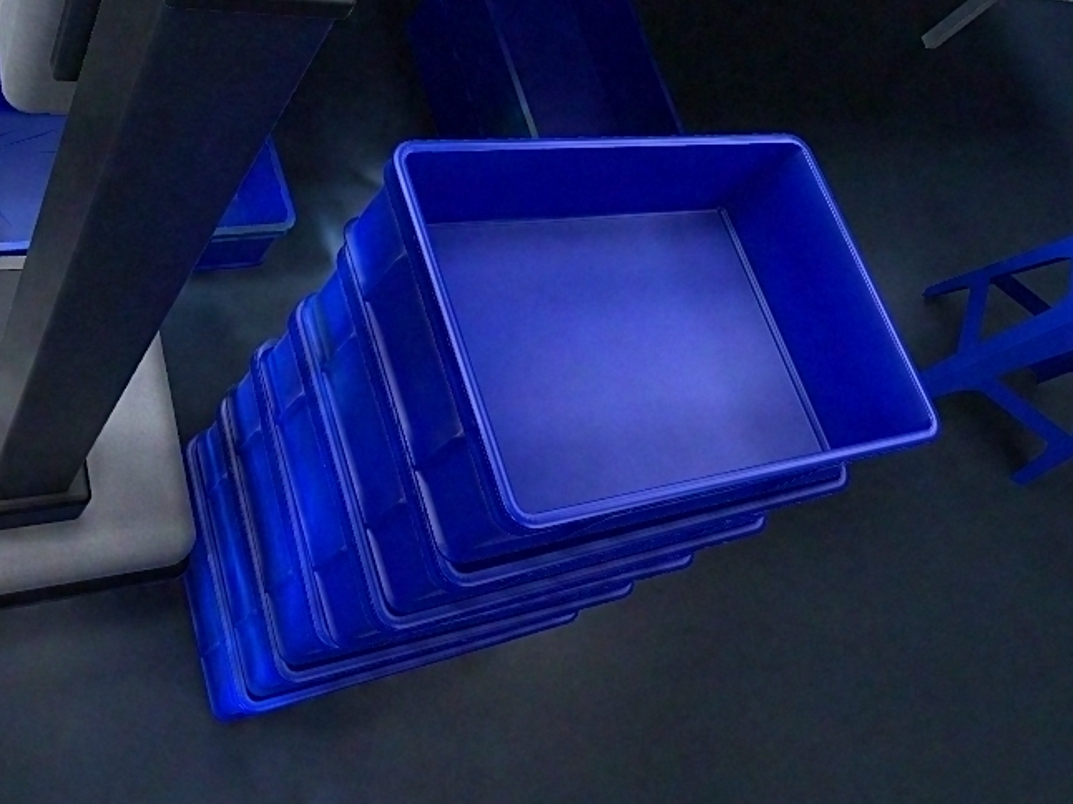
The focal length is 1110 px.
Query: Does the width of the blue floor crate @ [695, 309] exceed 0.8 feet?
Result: Yes.
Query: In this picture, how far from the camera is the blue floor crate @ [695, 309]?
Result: I'd say 4.4 feet.
